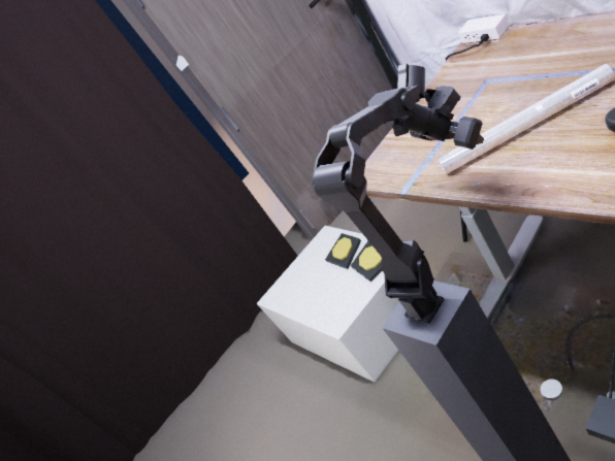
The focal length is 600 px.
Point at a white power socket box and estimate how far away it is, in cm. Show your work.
Pixel: (474, 34)
Endpoints: (458, 34), (509, 26)
Apparent span = √((509 − 458)² + (34 − 26)²) = 52 px
Real span ≈ 15.9 cm
Distance from the camera = focal length × real span ÷ apparent span = 600 × 15.9 ÷ 52 = 183.5 cm
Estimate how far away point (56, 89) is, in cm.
223.5
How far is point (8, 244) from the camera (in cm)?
221.5
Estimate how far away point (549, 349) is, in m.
2.016
